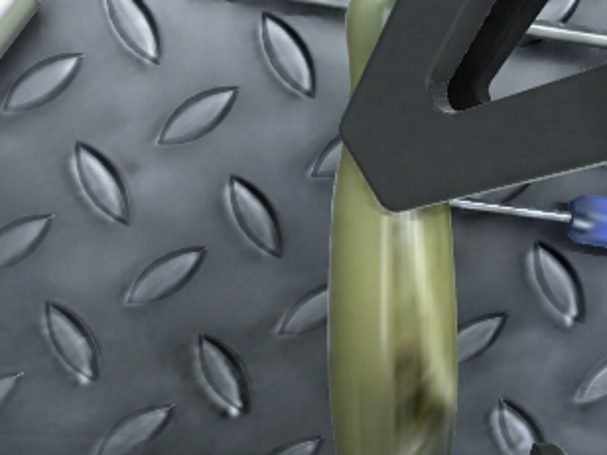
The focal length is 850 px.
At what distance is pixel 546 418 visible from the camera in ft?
0.836

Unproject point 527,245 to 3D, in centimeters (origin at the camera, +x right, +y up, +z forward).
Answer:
(6.7, -0.5, 25.0)

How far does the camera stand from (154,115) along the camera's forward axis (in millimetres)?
251

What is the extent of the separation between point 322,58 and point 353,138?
140 mm

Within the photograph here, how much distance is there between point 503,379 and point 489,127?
171 mm

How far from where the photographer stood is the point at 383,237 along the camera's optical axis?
0.372ft

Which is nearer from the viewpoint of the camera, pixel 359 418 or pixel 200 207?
pixel 359 418

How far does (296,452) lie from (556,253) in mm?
98

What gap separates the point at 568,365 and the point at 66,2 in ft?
0.600

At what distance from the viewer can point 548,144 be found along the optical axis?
9.4 cm

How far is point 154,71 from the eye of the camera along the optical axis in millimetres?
250

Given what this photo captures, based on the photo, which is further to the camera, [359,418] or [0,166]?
[0,166]

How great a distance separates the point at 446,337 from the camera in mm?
116

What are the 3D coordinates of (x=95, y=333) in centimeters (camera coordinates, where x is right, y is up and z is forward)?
(-6.2, -3.2, 25.8)

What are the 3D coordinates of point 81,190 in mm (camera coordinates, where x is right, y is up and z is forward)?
(-65, 11, 254)

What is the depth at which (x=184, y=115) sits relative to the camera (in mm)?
249

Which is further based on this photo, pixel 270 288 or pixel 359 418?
pixel 270 288

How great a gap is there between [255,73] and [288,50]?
0.012 m

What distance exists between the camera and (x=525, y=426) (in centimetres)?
25.4

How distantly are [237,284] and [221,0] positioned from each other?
8.3 cm

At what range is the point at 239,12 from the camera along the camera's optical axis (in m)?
0.247
